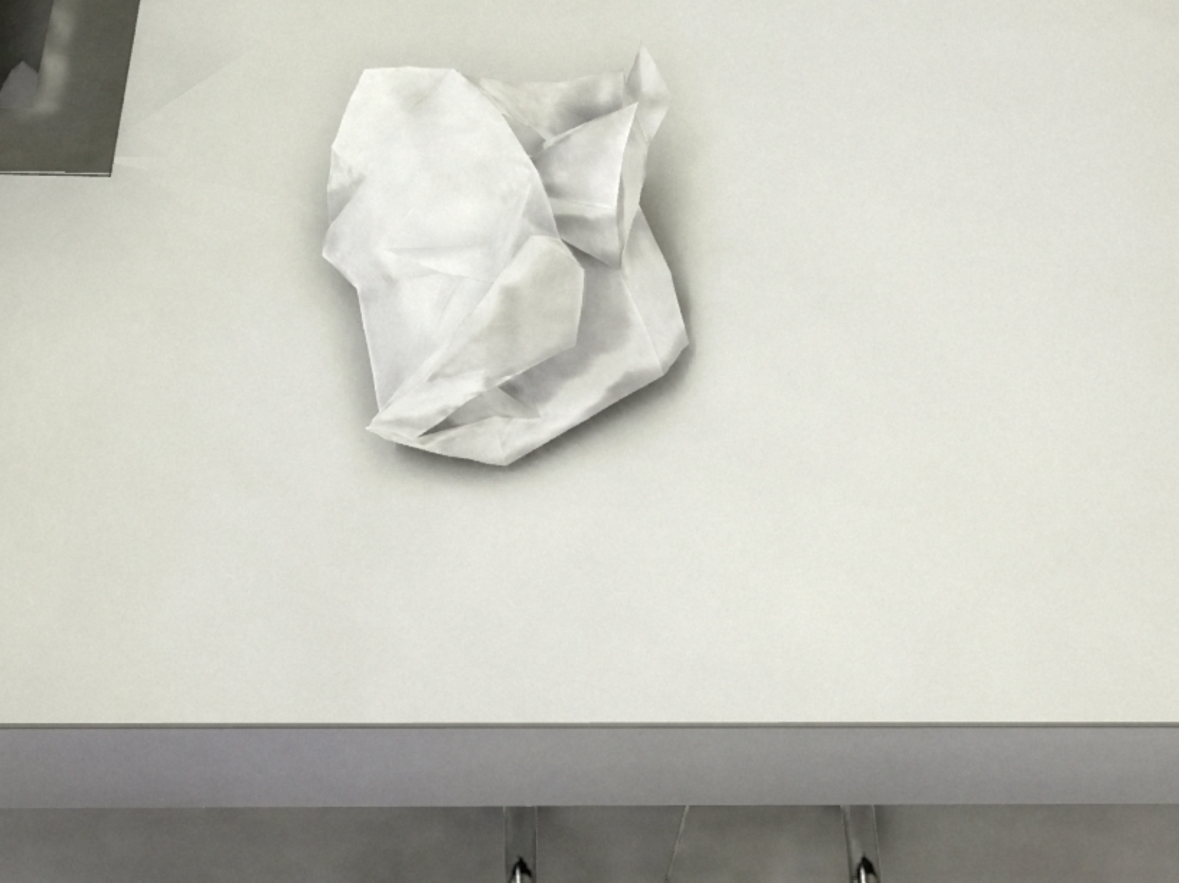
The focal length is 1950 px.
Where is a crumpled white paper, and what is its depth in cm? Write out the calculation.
Pixel: (505, 242)
Endpoints: (487, 79), (526, 453)
Apparent size = √((526 - 487)² + (453 - 79)²) = 376 px
Real size ≈ 7.7 cm
Distance = focal length × real size / apparent size = 1950 × 7.7 / 376 = 39.9 cm
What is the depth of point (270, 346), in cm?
40.6
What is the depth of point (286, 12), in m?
0.465
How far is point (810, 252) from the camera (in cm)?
43.1
